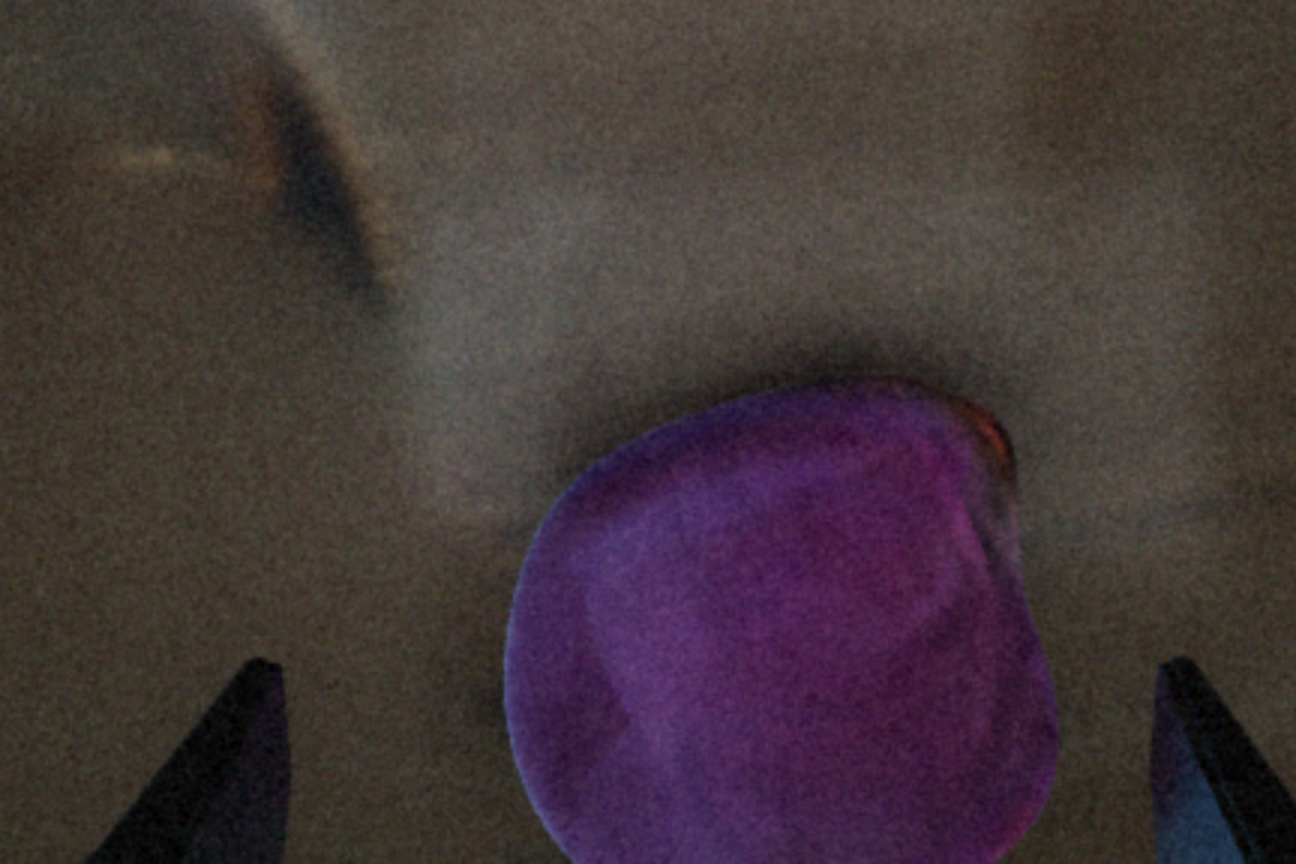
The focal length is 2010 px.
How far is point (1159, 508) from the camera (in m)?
0.204
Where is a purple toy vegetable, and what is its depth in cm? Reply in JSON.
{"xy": [847, 682], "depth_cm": 16.0}
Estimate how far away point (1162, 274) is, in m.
0.186
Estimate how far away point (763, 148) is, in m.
0.177
